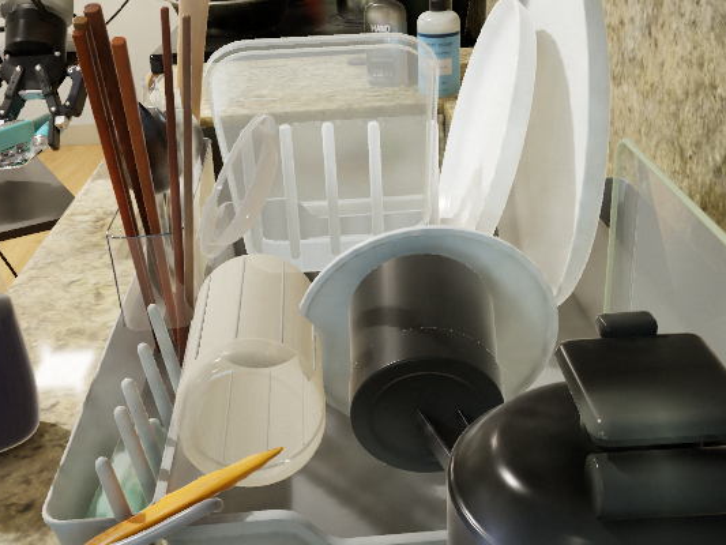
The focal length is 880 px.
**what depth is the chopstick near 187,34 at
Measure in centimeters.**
42.0cm

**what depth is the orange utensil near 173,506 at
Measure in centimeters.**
37.8cm

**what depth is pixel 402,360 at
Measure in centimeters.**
40.1cm

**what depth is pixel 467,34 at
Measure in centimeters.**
173.1cm

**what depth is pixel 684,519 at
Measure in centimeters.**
21.3cm

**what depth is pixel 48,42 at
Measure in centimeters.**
108.2cm

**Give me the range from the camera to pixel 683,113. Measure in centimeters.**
73.0cm

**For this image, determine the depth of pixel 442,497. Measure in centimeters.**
50.1cm

